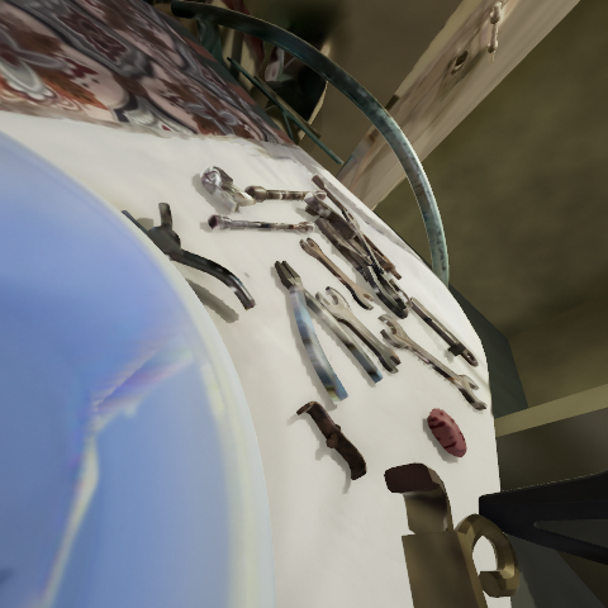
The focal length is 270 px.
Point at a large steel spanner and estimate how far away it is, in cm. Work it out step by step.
Position in the image: (462, 381)
Opposite edges: (391, 330), (487, 405)
Size in the image = √((487 - 391)² + (405 - 330)²) = 122 px
Physical size ≈ 18.0 cm
Depth = focal length × physical size / size in the image = 270 × 18.0 / 122 = 39.8 cm
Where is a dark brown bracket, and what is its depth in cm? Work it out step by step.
Position in the image: (331, 427)
Opposite edges: (305, 404), (364, 474)
Size in the image = √((364 - 305)² + (474 - 404)²) = 92 px
Physical size ≈ 6.6 cm
Depth = focal length × physical size / size in the image = 270 × 6.6 / 92 = 19.4 cm
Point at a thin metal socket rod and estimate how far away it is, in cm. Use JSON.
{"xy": [305, 228], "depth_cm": 40.8}
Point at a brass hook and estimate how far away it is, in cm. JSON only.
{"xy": [435, 556], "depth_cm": 7.1}
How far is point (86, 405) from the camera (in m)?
0.137
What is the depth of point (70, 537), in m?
0.113
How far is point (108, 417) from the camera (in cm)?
13.2
